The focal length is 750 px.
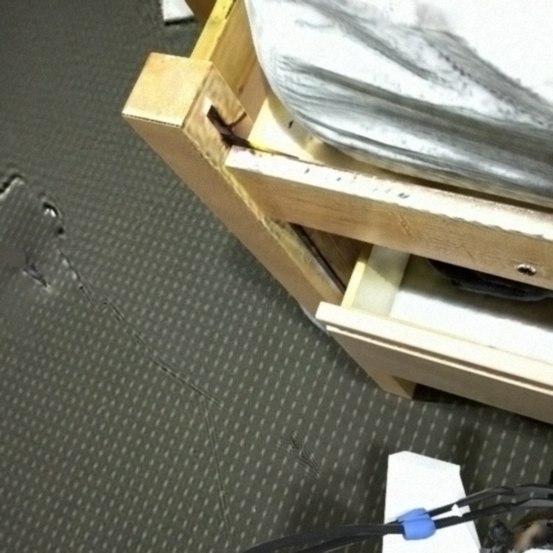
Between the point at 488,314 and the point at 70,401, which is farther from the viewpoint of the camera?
the point at 70,401

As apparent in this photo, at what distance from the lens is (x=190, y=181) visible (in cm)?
70.5

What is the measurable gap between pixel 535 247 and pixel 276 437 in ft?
3.492

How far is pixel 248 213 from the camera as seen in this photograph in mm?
731

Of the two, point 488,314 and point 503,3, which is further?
point 488,314

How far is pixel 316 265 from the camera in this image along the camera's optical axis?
88.9 cm

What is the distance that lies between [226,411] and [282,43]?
1203 mm

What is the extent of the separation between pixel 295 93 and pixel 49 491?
4.611 ft

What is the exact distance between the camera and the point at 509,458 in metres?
1.375

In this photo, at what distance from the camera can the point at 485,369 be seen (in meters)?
0.728

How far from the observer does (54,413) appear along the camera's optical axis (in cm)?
174.6

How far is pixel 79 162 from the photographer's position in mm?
1996

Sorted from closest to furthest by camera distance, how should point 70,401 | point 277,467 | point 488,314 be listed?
point 488,314, point 277,467, point 70,401

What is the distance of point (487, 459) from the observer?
138.8 centimetres

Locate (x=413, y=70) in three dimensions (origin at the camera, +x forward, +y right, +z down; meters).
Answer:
(0.427, 0.078, -0.117)

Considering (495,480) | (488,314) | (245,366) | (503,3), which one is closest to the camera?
(503,3)

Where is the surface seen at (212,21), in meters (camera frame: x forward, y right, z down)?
(0.640, -0.055, -0.217)

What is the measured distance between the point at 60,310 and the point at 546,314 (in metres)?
1.275

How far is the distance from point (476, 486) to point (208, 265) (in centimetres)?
75.8

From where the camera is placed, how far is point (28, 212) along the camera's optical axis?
1997 millimetres

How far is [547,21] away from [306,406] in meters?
1.249

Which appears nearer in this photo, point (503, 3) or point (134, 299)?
point (503, 3)

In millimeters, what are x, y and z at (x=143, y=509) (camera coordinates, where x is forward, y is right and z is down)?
(1586, -279, 489)
